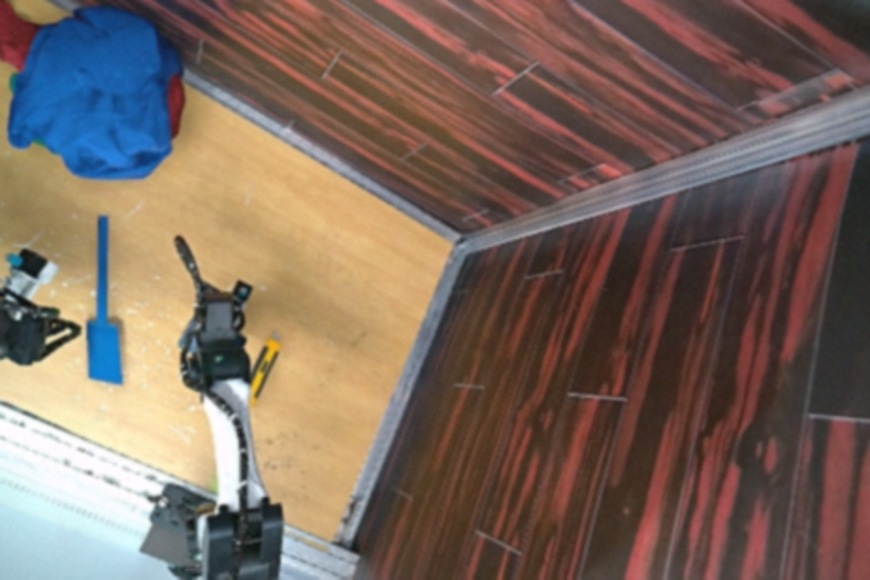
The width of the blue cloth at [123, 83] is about 26.1 cm.
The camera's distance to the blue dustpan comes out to 107.5 cm.
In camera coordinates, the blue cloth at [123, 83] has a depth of 105.9 cm.
